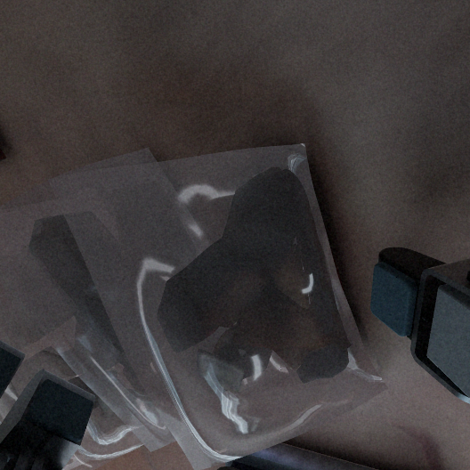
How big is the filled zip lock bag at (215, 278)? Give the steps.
True size ≈ 14.4 cm
Edge pixels: (175, 159), (272, 445)
Apparent size = √((272 - 175)² + (445 - 159)²) = 302 px
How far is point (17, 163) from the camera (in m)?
0.225
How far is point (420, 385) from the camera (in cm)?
17.7
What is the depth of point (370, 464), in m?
0.205
